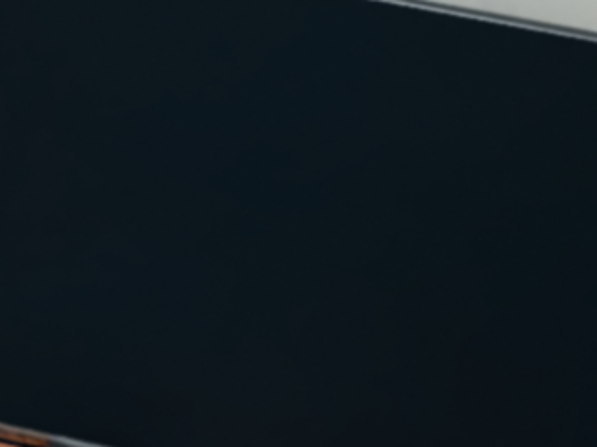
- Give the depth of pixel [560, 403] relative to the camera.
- Measured from the camera, pixel [560, 403] is 2.16 m away.
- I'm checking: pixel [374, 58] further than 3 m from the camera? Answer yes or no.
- no
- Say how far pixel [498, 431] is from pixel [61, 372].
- A string stretched from pixel [498, 431] to pixel [61, 372] would measure 0.23 m.
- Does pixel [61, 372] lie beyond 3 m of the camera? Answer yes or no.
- no
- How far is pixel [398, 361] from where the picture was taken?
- The camera sees pixel [398, 361] at a depth of 2.18 m.
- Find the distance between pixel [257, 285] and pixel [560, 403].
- Pixel [560, 403] lies at a distance from pixel [257, 285] of about 0.16 m.
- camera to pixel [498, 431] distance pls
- By my estimate, pixel [498, 431] is 2.19 m from the camera.
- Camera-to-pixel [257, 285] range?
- In camera coordinates, pixel [257, 285] has a depth of 2.19 m.
